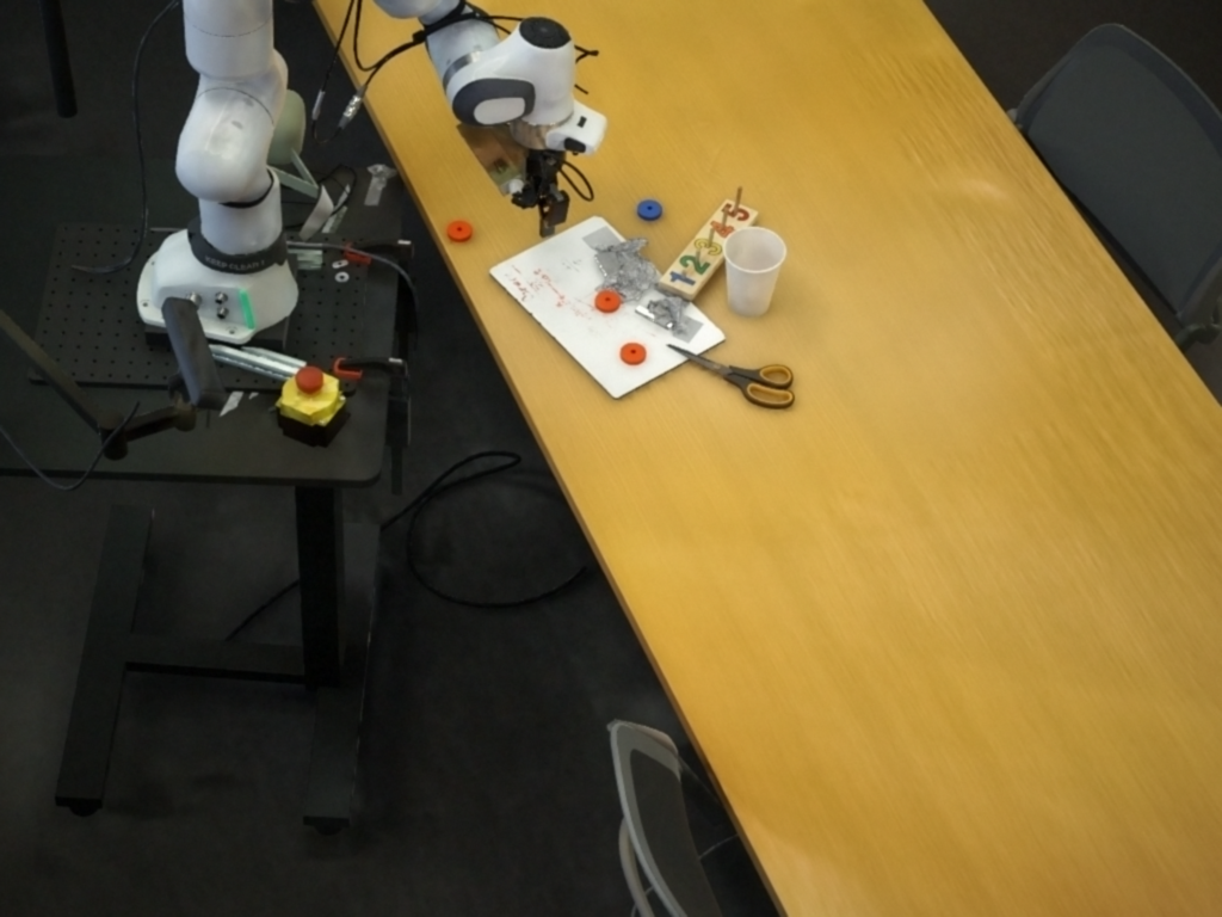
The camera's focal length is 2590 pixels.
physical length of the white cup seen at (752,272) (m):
0.13
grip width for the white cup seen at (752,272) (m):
0.07
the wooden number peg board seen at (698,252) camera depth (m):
3.71
